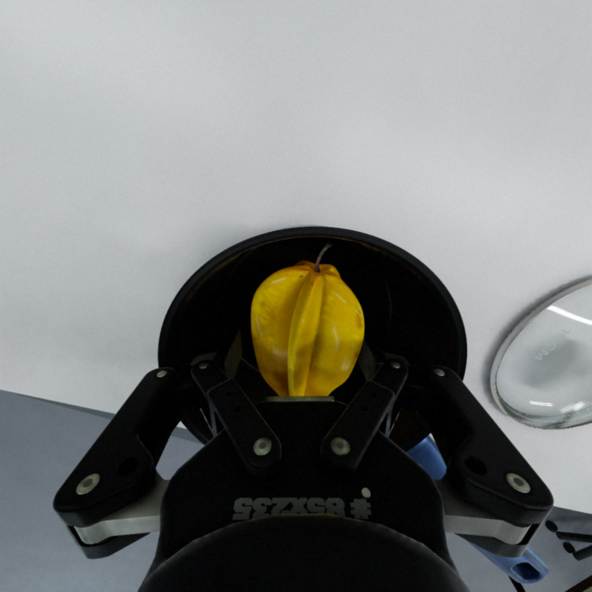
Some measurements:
In this image, the depth of the surface at (x=136, y=302) is roughly 211 mm.
Between the surface at (x=193, y=474) and the yellow star fruit at (x=284, y=328), the one more in the foreground is the surface at (x=193, y=474).
Seen from the camera, of the surface at (x=469, y=118) and the surface at (x=529, y=224) the further one is the surface at (x=529, y=224).
The distance from the camera to the surface at (x=7, y=32) comes out to 144 mm.
The range from the camera to the surface at (x=20, y=26) is 143 mm.
From where the picture was taken, the surface at (x=403, y=510) is about 64 mm away.
Between the yellow star fruit at (x=284, y=328) and the surface at (x=7, y=32), the distance is 251 mm.
